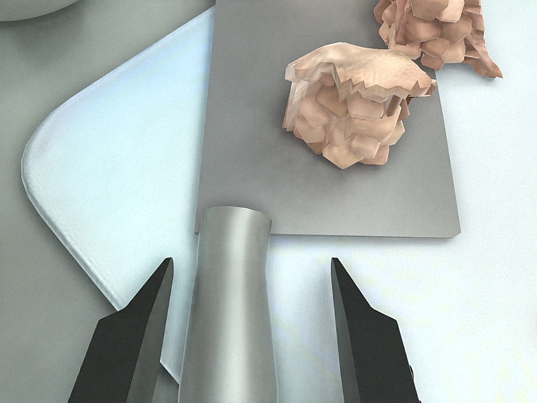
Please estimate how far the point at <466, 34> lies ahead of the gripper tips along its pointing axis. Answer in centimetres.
Roughly 6.4 centimeters
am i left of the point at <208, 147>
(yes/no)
No
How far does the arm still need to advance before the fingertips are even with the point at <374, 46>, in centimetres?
Roughly 8.6 centimeters
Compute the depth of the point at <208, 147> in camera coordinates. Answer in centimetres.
Roughly 17.8 centimeters
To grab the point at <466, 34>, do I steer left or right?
Right
